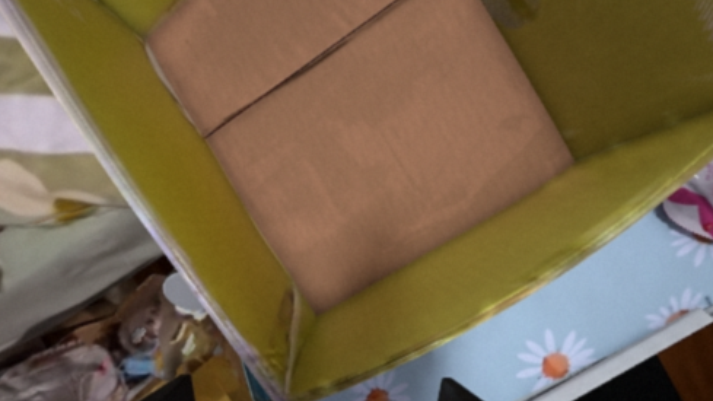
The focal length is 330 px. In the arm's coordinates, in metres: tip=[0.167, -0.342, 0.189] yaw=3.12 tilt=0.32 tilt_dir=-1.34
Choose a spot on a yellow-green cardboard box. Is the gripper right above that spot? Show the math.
Yellow-green cardboard box: at (640, 83)
Where the gripper would land: (338, 292)
Error right in the image ≈ 0.162 m
Error up in the image ≈ 0.132 m
Image right, in the arm's axes = (cos(yaw), sin(yaw)) = (cos(3.12), sin(3.12)) = (-1.000, 0.022)
Image up, in the arm's axes = (-sin(yaw), cos(yaw)) = (-0.022, -1.000)
Move = error right × image right + error up × image up = 0.162 × (-1.000, 0.022) + 0.132 × (-0.022, -1.000) = (-0.165, -0.128) m
New position = tip + move = (0.167, -0.342) + (-0.165, -0.128) = (0.002, -0.470) m
Length of the move = √((-0.165)² + (-0.128)²) = 0.209 m
Lined up (within 0.02 m)? 0.209 ≥ 0.02, so no
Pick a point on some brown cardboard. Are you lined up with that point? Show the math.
Brown cardboard: at (362, 83)
Where the gripper would land: (338, 292)
Error right in the image ≈ 0.015 m
Error up in the image ≈ 0.161 m
Image right, in the arm's axes = (cos(yaw), sin(yaw)) = (cos(3.12), sin(3.12)) = (-1.000, 0.022)
Image up, in the arm's axes = (-sin(yaw), cos(yaw)) = (-0.022, -1.000)
Move = error right × image right + error up × image up = 0.015 × (-1.000, 0.022) + 0.161 × (-0.022, -1.000) = (-0.019, -0.161) m
New position = tip + move = (0.167, -0.342) + (-0.019, -0.161) = (0.148, -0.503) m
Length of the move = √((-0.019)² + (-0.161)²) = 0.162 m
Lined up (within 0.02 m)? 0.162 ≥ 0.02, so no
